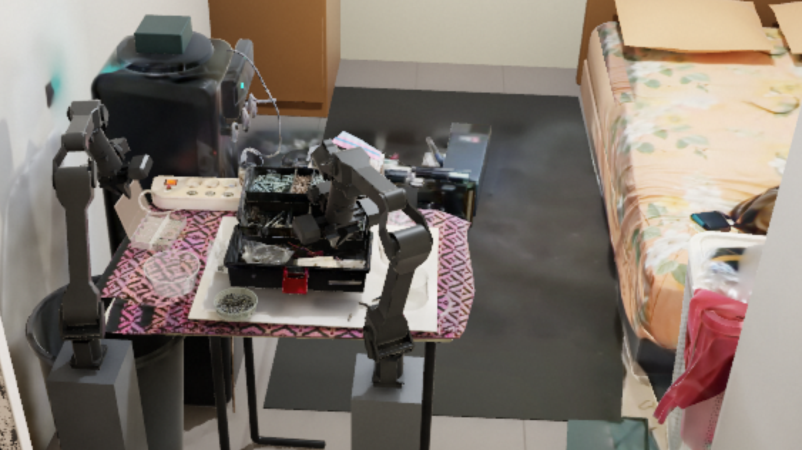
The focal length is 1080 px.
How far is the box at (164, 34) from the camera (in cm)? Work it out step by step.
Physical size ~ 15.2 cm
Edges: (133, 34), (192, 34)
Size in pixels = 192 - 133 = 59 px
Depth = focal length * physical size / size in pixels = 1080 * 15.2 / 59 = 278.2 cm
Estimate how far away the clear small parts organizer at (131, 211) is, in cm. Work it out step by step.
Physical size ~ 15.9 cm
Edges: (118, 201), (173, 243)
Size in pixels = sqrt((173 - 118)**2 + (243 - 201)**2) = 69 px
Depth = focal length * physical size / size in pixels = 1080 * 15.9 / 69 = 248.9 cm
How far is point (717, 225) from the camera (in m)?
3.29
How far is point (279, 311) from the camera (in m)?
2.33
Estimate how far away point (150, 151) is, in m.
2.70
